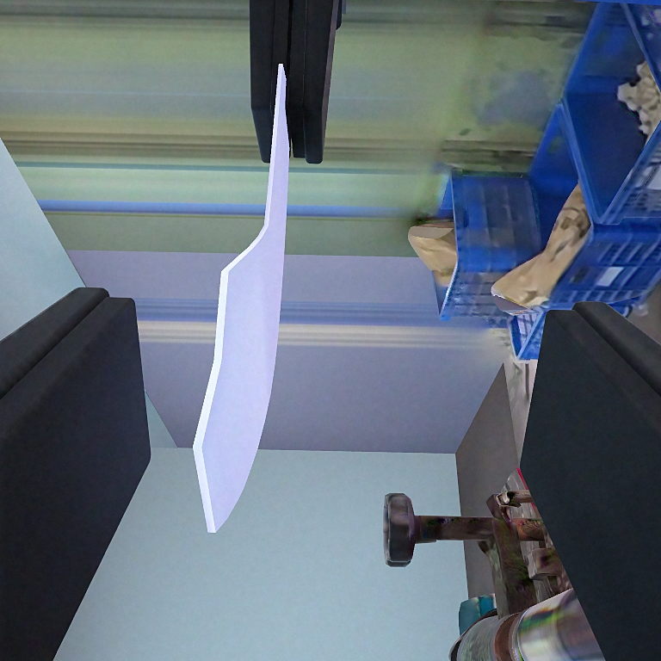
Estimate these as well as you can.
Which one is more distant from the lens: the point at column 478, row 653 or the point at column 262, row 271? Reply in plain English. My answer is the point at column 478, row 653.
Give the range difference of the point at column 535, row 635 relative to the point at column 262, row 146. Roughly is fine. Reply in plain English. Close to 5 in.
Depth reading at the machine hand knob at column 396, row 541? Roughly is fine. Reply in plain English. I'd say 14 in.
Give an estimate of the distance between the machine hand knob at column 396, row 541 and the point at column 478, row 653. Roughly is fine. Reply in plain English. Straight line: 3 in.
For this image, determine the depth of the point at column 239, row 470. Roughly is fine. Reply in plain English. It's about 3 in away.
